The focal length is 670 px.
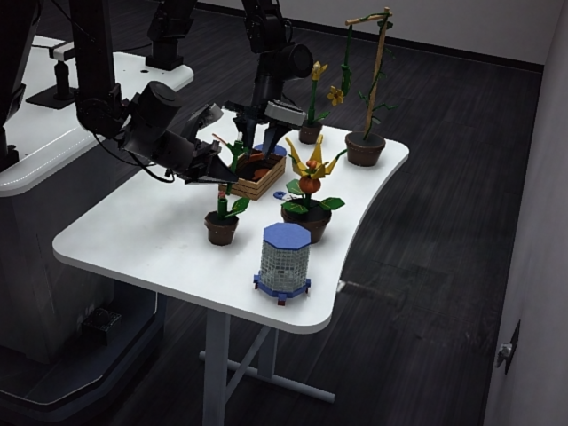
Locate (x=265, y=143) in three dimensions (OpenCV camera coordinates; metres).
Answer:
(-0.035, -0.135, 1.291)

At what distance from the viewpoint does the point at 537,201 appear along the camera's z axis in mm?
1880

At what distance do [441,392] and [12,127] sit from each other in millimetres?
1252

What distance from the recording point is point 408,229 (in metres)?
2.506

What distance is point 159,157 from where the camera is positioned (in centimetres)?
105.3

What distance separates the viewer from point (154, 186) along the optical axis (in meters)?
1.250

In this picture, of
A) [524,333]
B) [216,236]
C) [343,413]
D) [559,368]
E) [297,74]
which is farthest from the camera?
[343,413]

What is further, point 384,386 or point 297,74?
point 384,386

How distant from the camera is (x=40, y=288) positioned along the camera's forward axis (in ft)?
4.698

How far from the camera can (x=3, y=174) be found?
3.509ft

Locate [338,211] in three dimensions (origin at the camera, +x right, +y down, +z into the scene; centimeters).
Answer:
(10.1, -0.2, 123.0)

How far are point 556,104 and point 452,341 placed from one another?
34.68 inches

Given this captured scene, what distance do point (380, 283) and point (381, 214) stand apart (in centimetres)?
46.2

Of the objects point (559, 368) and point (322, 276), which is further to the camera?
point (322, 276)

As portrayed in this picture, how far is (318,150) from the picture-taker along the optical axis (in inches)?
43.48

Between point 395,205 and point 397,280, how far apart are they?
1.709 ft

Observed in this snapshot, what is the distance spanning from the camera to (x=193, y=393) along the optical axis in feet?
5.571
